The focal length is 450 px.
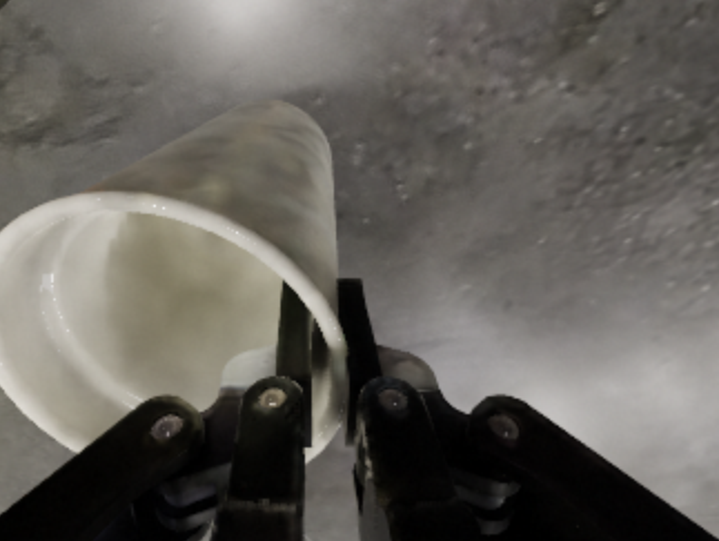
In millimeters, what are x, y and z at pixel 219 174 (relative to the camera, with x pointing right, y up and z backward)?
(-34, 23, -101)

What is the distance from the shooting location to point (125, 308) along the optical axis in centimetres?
14.0

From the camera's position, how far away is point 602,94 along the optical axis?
0.794 feet

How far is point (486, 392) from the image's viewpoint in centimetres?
36.2

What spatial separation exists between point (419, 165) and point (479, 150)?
34 millimetres

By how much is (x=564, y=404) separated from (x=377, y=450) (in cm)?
32.7

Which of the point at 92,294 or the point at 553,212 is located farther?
the point at 553,212

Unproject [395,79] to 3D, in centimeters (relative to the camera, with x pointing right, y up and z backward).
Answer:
(1.7, 10.5, -23.7)

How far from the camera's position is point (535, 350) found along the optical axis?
337 millimetres

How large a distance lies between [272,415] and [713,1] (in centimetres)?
27.0

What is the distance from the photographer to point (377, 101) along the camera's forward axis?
243 millimetres

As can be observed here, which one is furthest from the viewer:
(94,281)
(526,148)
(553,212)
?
(553,212)

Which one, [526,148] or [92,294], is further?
[526,148]

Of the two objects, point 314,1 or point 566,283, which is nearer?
point 314,1

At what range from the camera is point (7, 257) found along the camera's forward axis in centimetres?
8.6

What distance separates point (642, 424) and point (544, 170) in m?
0.221

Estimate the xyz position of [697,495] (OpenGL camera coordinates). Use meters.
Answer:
(0.258, -0.170, -0.412)

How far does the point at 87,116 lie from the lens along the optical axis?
0.248 meters

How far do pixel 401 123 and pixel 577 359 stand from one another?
209mm

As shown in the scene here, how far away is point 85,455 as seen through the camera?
70 millimetres

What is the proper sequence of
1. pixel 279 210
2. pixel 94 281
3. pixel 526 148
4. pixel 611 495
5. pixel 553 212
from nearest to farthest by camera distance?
pixel 611 495 < pixel 279 210 < pixel 94 281 < pixel 526 148 < pixel 553 212

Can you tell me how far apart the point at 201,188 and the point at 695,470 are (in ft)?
1.466

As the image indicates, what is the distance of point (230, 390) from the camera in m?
0.091
